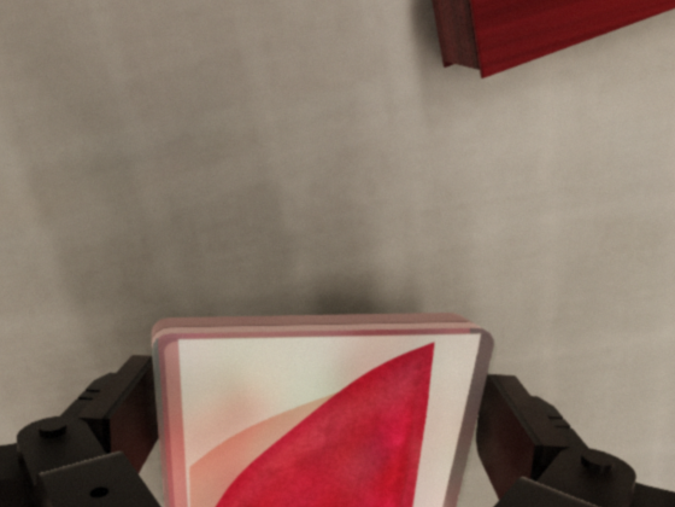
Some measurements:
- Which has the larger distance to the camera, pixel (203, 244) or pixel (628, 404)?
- Pixel (628, 404).
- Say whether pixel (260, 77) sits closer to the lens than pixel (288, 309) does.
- Yep.
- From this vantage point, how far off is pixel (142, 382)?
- 12.7 cm.
